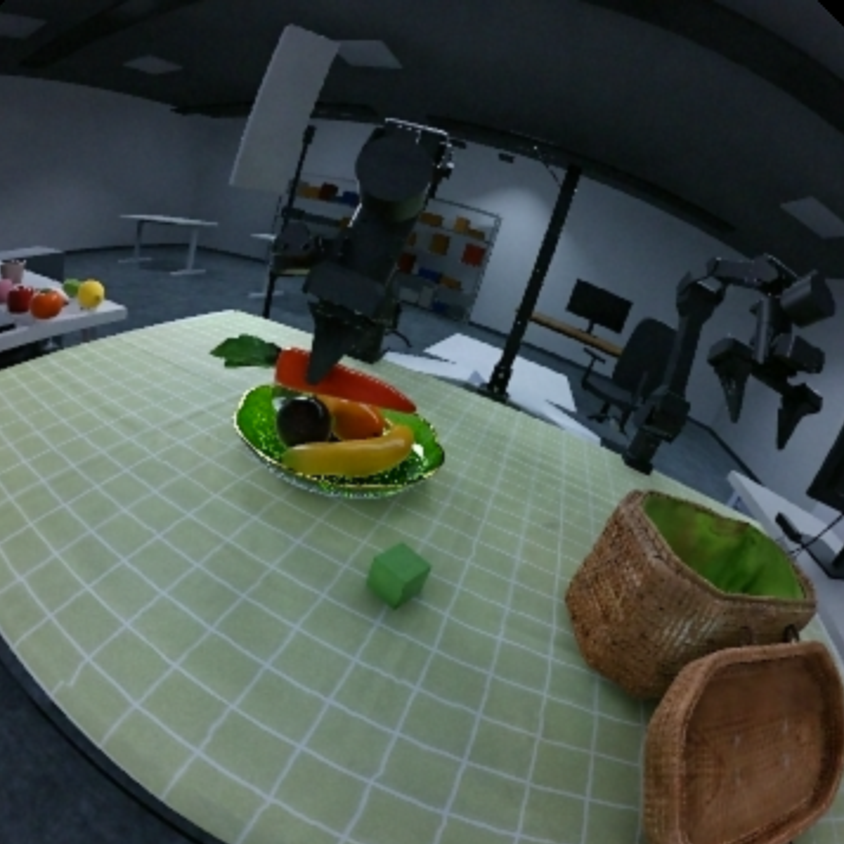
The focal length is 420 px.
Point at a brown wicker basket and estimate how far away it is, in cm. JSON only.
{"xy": [755, 689], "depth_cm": 21.8}
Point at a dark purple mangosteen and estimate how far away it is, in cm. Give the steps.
Location: (294, 429)
Opposite edges: (274, 425), (332, 414)
Size in pixels = sqrt((332 - 274)^2 + (425 - 414)^2) = 59 px
Real size ≈ 6.4 cm
Distance from the camera = focal length * real size / size in pixels = 420 * 6.4 / 59 = 45.6 cm
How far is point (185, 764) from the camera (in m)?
0.162
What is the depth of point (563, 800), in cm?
19.5
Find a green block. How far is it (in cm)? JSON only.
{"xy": [393, 578], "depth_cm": 30.6}
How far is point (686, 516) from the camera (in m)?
0.363
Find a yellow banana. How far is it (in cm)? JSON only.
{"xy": [377, 462], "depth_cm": 44.9}
